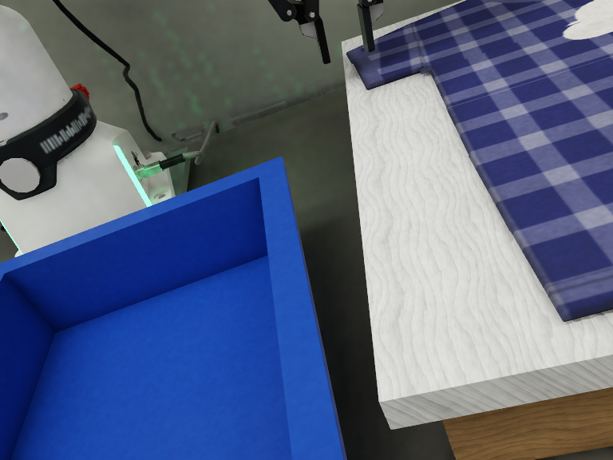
**Question:** Order point 174,260 and point 40,17 by distance to the camera: which is closest? Reply in plain English.
**Answer:** Point 174,260 is nearer.

**Question:** 23 cm — is point 369,35 closer than that to the camera?
**Answer:** Nope

**Question:** In this picture, how far from the camera is point 424,119? Reply in plain English.
**Answer:** 41.3 cm.

**Question:** From point 243,147, how far is point 267,279? Reply in plain English.
**Answer:** Best guess: 28.6 cm.

**Question:** Tell me which of point 243,147 and point 88,242 sits nearer to the lens. Reply in plain English.
**Answer:** It looks like point 88,242 is nearer.

